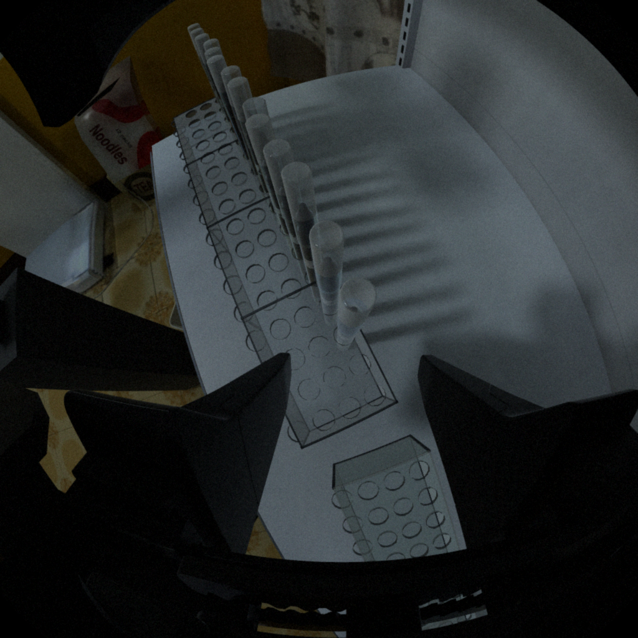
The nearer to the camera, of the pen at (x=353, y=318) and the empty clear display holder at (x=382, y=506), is the pen.
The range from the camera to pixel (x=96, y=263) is ninety-seven centimetres.
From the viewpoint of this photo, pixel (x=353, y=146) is twenty-four centimetres away.
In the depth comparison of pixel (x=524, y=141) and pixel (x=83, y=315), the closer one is pixel (x=524, y=141).
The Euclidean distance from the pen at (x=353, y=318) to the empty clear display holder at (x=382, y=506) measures twelve centimetres.
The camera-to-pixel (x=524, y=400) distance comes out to six centimetres.
